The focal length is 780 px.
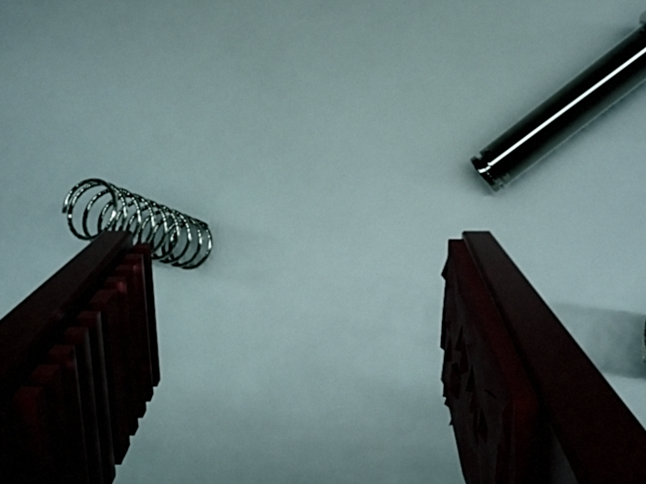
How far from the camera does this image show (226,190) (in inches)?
9.58

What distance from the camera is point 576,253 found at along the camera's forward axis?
0.201 metres

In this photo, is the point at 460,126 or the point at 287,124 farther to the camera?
the point at 287,124

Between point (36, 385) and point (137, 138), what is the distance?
0.653ft

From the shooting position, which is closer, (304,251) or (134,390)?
(134,390)

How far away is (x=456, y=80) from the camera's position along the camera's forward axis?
0.222 metres

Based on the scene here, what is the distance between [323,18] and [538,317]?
7.24 inches

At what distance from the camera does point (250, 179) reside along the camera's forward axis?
241 mm

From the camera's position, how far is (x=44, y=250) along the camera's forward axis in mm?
265

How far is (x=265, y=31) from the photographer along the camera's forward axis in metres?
0.249

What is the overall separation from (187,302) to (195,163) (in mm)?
44

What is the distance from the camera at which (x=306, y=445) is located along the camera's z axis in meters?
0.218

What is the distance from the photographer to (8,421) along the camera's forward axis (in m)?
0.066

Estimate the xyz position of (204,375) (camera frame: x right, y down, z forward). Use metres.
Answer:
(-0.035, 0.039, 0.234)

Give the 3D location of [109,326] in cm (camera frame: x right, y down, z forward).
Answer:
(-2.3, 0.9, 8.6)

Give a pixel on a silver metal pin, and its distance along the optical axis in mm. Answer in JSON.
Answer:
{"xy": [548, 134], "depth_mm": 198}

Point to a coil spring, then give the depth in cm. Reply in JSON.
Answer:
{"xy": [121, 191], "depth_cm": 20.6}

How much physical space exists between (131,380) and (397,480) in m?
0.129

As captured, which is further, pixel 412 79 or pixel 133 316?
pixel 412 79
